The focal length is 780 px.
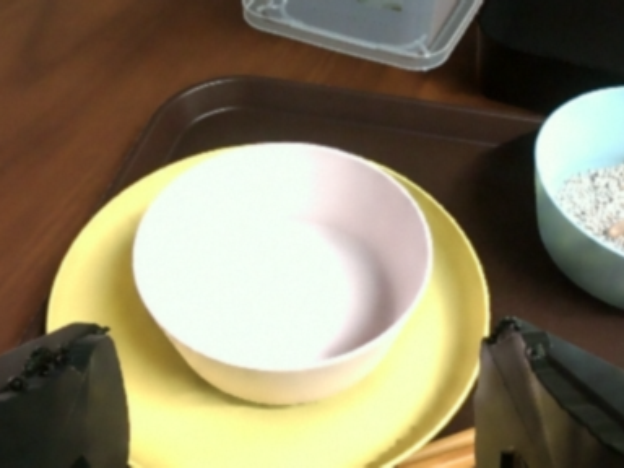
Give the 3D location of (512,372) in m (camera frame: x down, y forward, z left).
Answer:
(0.012, 0.065, -0.017)

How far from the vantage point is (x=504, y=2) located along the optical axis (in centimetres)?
48.7

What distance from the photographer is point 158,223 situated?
0.331 m

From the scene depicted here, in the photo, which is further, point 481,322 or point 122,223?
point 122,223

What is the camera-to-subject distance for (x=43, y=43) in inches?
19.73

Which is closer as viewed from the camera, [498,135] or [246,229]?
[246,229]

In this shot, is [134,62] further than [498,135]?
Yes

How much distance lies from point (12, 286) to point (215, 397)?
120 millimetres

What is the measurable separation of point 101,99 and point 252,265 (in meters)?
0.167

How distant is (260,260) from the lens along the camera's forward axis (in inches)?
14.41

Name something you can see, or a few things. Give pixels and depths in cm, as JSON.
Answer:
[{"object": "clear plastic bin", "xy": [327, 39], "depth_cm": 48.3}]

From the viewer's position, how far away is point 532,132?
0.422 m

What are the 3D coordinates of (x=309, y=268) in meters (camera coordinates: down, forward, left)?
(0.016, 0.363, 0.001)

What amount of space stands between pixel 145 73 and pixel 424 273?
25.5 centimetres

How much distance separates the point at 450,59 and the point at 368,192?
0.176m

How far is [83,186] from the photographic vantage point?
415mm

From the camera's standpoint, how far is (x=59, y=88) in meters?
0.470

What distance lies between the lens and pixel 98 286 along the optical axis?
357 millimetres
